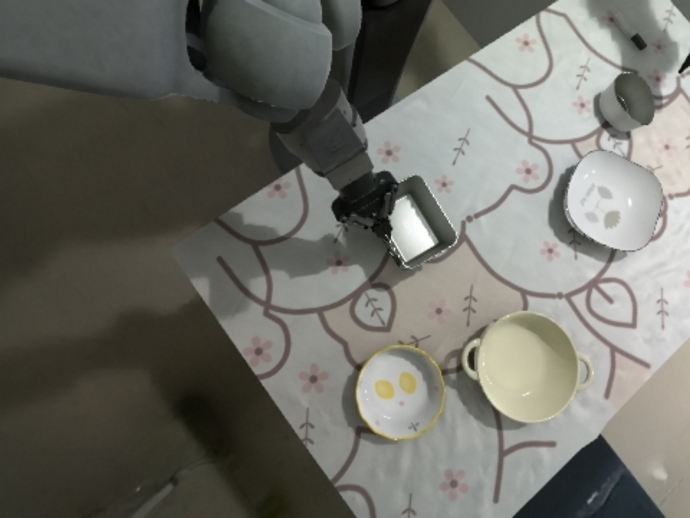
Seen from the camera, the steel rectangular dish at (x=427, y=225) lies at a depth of 49.5 centimeters.
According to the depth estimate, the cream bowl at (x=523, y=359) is 48.7 centimeters from the camera.
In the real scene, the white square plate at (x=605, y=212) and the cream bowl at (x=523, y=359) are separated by 33.7 centimeters, point to point.
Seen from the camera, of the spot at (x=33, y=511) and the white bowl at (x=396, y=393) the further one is the spot at (x=33, y=511).
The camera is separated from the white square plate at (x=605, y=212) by 51.8 centimeters.
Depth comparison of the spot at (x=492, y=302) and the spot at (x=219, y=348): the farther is the spot at (x=219, y=348).
